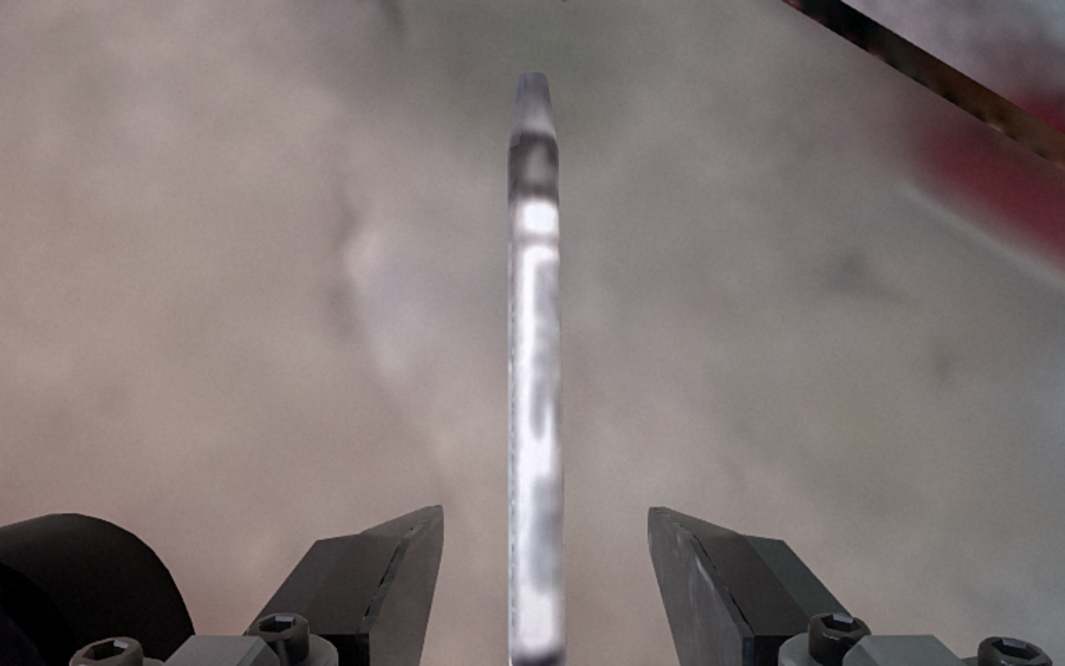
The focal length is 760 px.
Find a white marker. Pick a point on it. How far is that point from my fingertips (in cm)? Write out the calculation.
Where the fingertips would meet: pixel (545, 524), depth: about 13.3 cm
White marker: pixel (529, 323), depth: about 14.2 cm
Forward = object depth - fingertip depth = 14.2 - 13.3 = 0.9 cm
Right of the fingertips: about -0.3 cm
Down from the fingertips: about -3.5 cm
Distance = sqrt(forward^2 + right^2 + down^2) = sqrt(0.9^2 + (-0.3)^2 + (-3.5)^2) = 3.6 cm
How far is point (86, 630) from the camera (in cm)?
11.9
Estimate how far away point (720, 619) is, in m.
0.082
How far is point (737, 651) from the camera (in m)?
0.075
